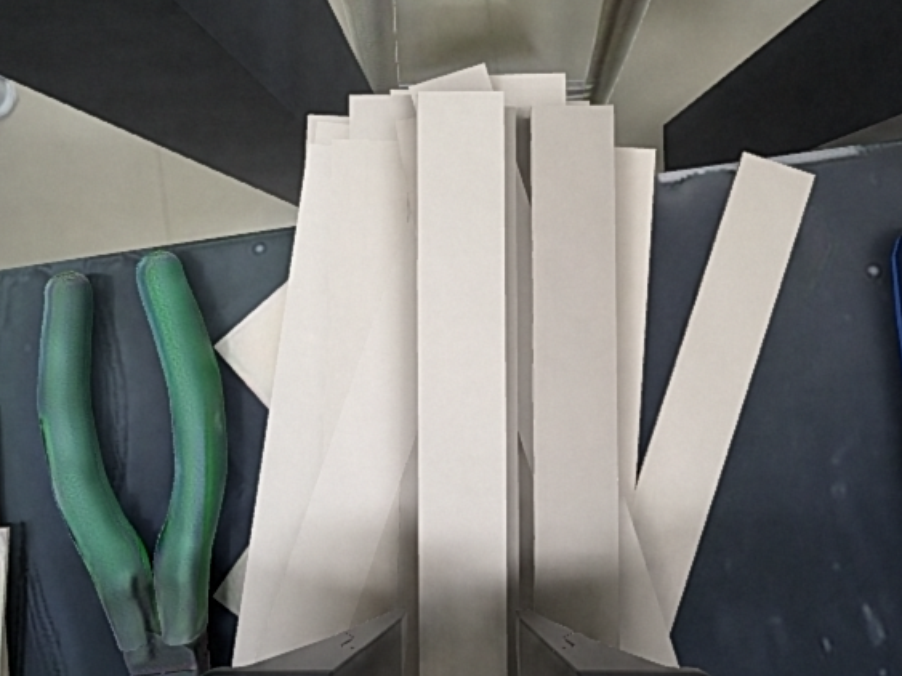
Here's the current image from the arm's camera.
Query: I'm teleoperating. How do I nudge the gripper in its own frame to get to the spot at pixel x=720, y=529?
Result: 9.0 centimetres right / 1.8 centimetres up / 2.6 centimetres forward
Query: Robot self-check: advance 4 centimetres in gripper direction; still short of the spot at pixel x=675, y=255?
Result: no
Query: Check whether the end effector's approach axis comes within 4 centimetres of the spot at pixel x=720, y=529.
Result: no
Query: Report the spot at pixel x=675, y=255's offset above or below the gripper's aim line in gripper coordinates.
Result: 11.4 centimetres up
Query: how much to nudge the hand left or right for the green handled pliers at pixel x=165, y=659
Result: 9.6 centimetres left
